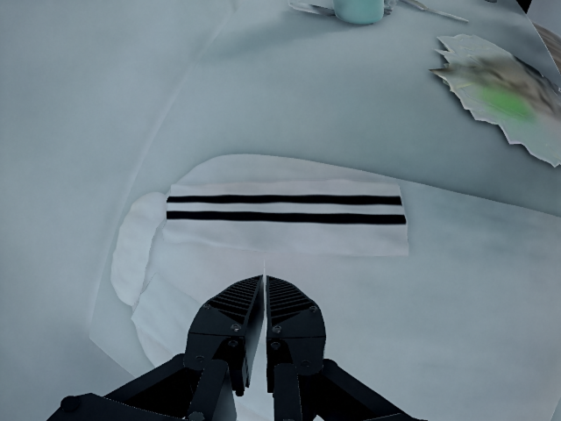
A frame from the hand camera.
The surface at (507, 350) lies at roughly 12.9 centimetres from the camera.
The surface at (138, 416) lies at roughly 3.3 centimetres from the camera.
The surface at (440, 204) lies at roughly 18.8 centimetres from the camera.
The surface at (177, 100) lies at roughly 32.4 centimetres from the camera.
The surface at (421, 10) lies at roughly 28.5 centimetres from the camera.
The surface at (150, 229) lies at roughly 23.5 centimetres from the camera.
